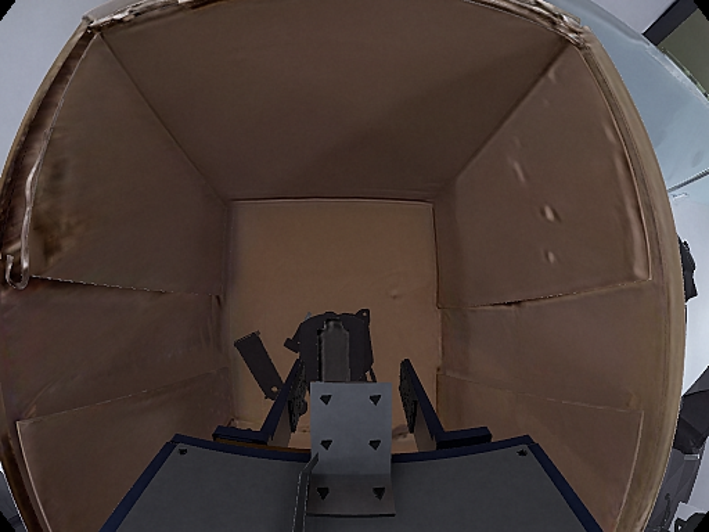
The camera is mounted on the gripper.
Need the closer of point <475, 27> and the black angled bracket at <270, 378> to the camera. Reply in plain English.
Point <475, 27>, by the look of it.

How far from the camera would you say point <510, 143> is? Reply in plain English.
Depth: 19.6 cm.

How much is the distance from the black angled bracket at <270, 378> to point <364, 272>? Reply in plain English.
The distance is about 17.6 cm.

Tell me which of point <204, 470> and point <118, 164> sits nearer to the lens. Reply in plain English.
The closer one is point <204, 470>.

